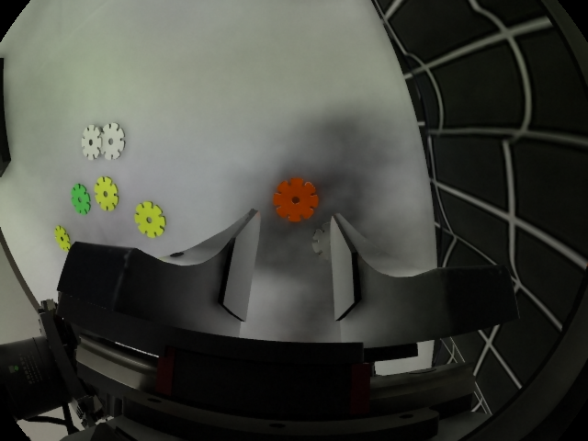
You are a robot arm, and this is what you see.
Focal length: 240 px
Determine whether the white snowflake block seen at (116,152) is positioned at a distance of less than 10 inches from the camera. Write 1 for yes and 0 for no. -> 1
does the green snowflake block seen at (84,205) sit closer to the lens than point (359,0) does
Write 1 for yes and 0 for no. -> 0
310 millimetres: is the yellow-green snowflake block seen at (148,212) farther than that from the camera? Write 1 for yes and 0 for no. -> 0
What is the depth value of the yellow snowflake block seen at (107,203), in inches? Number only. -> 6.6
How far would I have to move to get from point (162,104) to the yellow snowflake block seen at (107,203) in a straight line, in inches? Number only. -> 4.0
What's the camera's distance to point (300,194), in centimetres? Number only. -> 16.6
